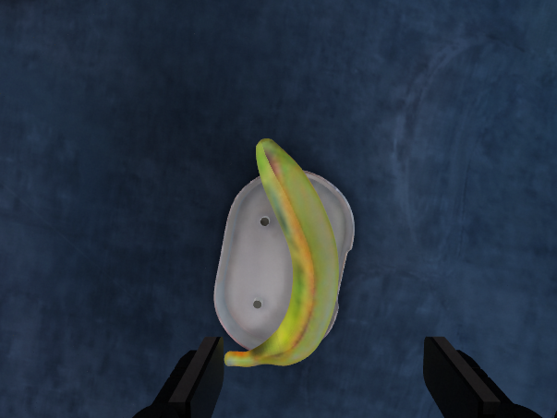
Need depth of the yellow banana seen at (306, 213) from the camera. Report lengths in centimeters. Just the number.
21.6
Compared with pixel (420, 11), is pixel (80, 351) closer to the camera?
no
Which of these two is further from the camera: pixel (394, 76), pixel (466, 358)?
pixel (394, 76)
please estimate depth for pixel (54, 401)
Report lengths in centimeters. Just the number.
30.4
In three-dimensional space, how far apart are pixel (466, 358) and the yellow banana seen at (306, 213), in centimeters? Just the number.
12.9
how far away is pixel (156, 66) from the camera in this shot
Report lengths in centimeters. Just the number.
25.3
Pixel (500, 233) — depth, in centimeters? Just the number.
25.2
